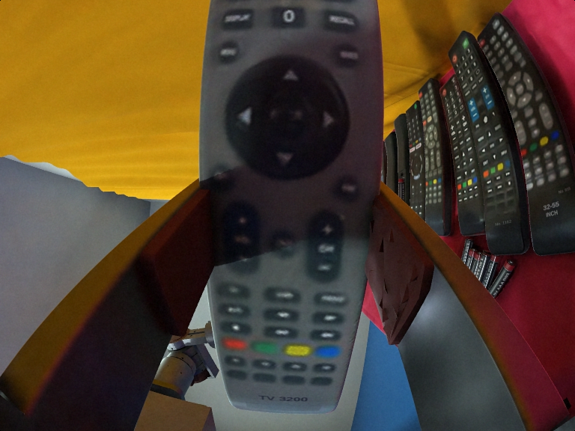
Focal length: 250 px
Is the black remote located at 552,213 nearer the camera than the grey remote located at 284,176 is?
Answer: no
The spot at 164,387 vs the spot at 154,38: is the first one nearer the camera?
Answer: no
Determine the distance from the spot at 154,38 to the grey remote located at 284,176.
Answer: 32.5 cm
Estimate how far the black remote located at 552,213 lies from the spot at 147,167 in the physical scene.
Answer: 111.0 cm
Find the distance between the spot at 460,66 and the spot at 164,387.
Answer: 71.9 cm
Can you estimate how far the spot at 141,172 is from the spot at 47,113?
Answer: 61.5 cm
